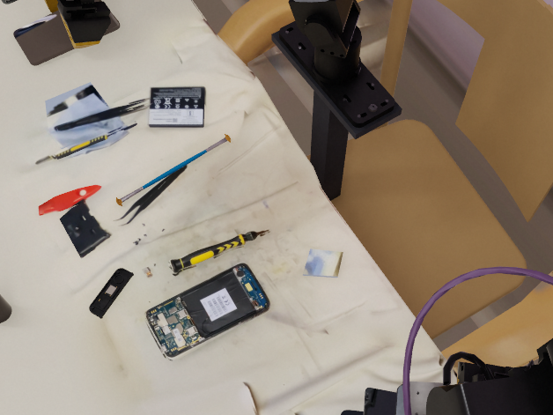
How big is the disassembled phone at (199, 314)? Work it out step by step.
Physical span ≈ 13.8 cm
Edges: (156, 338), (258, 282)
Span in the image = √((258 - 156)² + (338 - 282)²) = 116 px
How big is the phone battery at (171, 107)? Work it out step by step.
Physical span ≈ 7.3 cm
Edges: (149, 107), (204, 107)
Span in the image = 204 - 149 = 55 px
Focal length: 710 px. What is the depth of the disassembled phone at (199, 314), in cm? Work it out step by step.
Distance = focal length × physical span / span in the image = 710 × 13.8 / 116 = 84.5 cm
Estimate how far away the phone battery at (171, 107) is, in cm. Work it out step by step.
Distance = focal length × physical span / span in the image = 710 × 7.3 / 55 = 94.2 cm
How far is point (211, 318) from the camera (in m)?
0.84
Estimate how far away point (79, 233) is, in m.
0.88
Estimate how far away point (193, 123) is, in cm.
95.4
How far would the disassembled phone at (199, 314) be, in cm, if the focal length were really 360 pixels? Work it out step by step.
Distance = focal length × physical span / span in the image = 360 × 13.8 / 116 = 42.8 cm
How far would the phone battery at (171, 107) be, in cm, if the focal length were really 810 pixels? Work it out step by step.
Distance = focal length × physical span / span in the image = 810 × 7.3 / 55 = 107.5 cm
